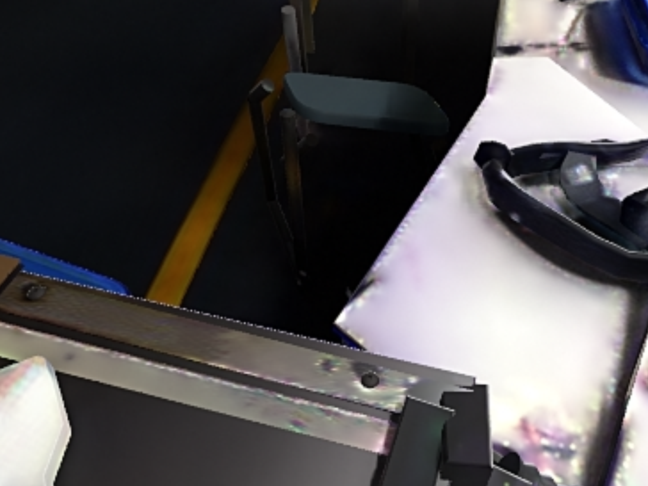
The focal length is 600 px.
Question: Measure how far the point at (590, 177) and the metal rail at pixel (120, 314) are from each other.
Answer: 0.372 meters

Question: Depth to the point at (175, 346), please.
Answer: 0.299 meters

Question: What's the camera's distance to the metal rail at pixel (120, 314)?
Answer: 0.315 meters

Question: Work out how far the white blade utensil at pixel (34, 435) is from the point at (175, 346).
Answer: 0.069 meters

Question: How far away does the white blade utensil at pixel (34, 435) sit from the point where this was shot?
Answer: 0.262 meters

